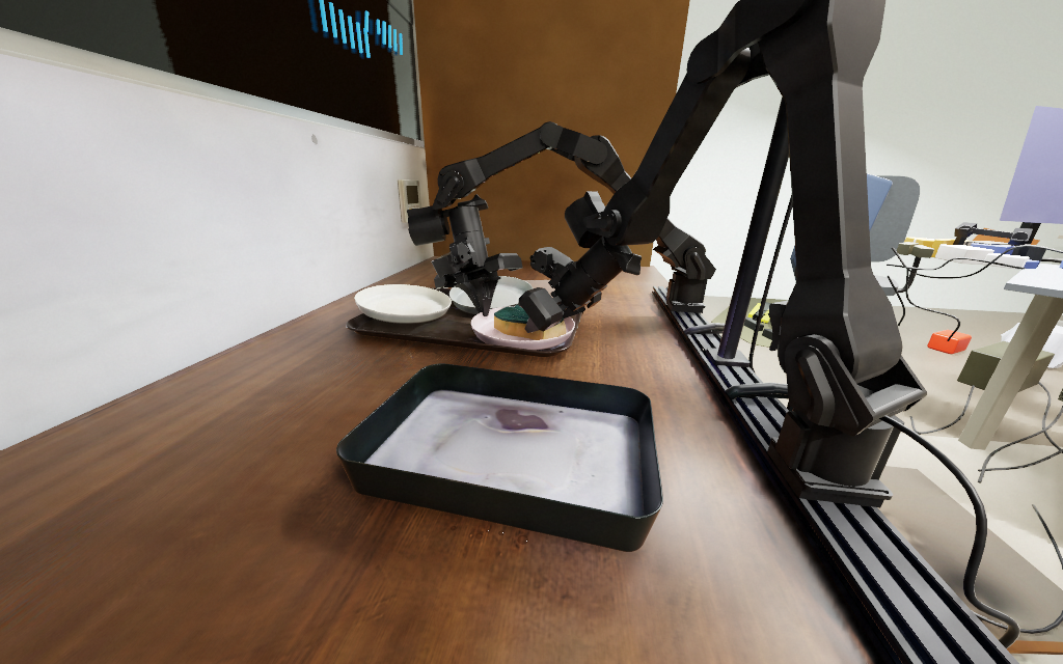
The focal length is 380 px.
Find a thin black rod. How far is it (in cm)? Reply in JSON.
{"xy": [777, 254], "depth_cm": 47.5}
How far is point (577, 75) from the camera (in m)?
1.12
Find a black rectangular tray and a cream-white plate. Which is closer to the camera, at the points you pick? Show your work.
Black rectangular tray: pixel (427, 435), depth: about 38.6 cm
Cream-white plate: pixel (396, 303), depth: about 78.5 cm
Comparison: 38.6 < 78.5
Closer to the camera: black rectangular tray
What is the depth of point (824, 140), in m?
0.28
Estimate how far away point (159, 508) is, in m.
0.31
